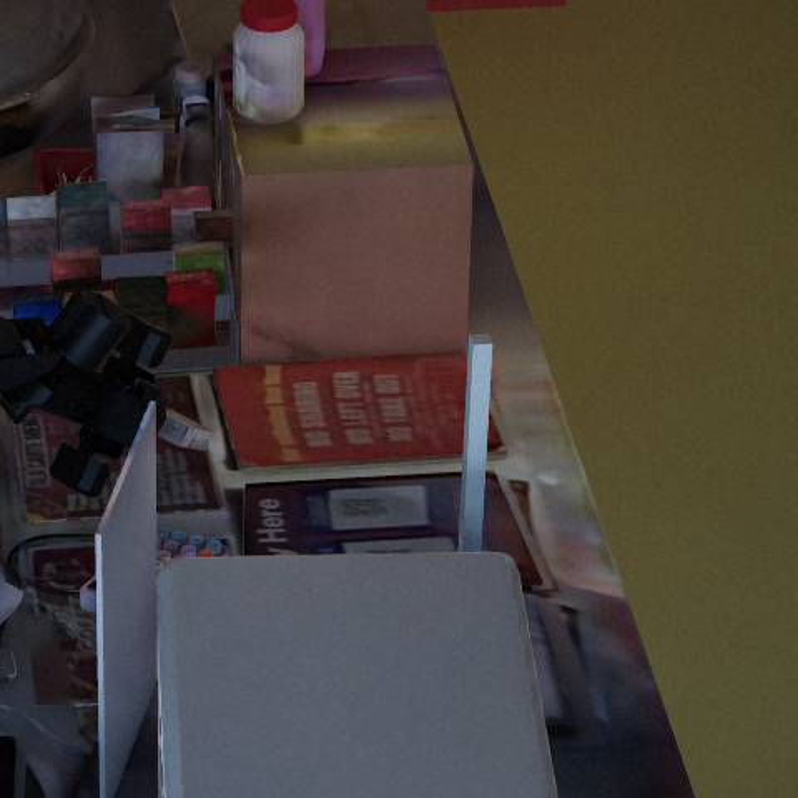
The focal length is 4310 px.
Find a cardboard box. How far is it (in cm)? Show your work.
Location: (368, 261)
Endpoints: (231, 209), (471, 198)
Span in pixels = √((471 − 231)² + (209 − 198)²) = 240 px
Real span ≈ 26.0 cm
Depth = focal length × real span ÷ span in pixels = 4310 × 26.0 ÷ 240 = 466.9 cm
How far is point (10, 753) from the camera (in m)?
4.116
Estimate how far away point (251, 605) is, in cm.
362.8
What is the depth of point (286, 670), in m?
3.548
